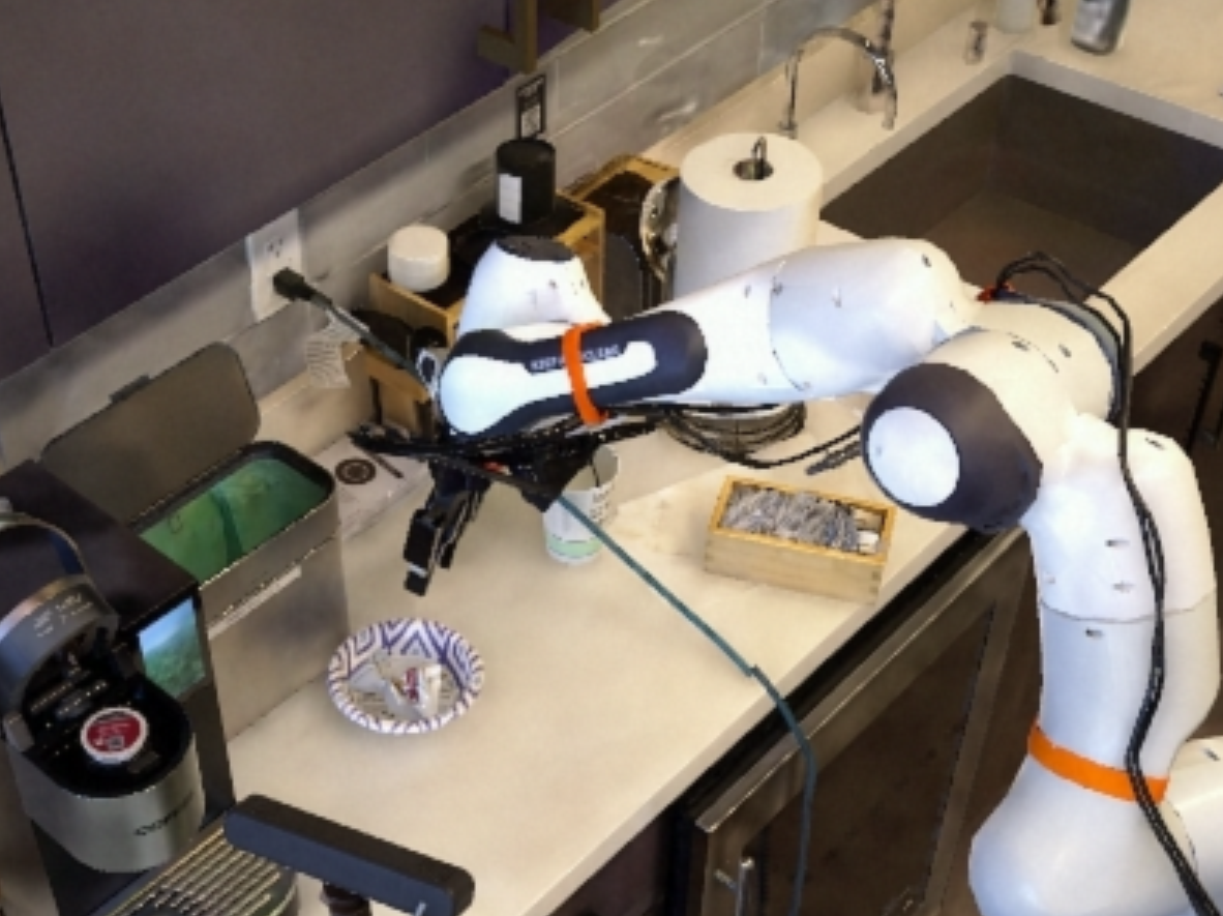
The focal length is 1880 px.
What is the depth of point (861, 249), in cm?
129.2
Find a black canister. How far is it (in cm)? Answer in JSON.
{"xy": [535, 203], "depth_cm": 205.5}
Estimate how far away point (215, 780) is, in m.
1.68
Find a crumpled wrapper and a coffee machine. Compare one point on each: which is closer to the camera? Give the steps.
Crumpled wrapper: pixel (420, 703), depth ~ 181.7 cm
Coffee machine: pixel (35, 572), depth ~ 154.2 cm
Compare the depths: 154.2 < 181.7
Answer: coffee machine
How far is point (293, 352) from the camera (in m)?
2.05
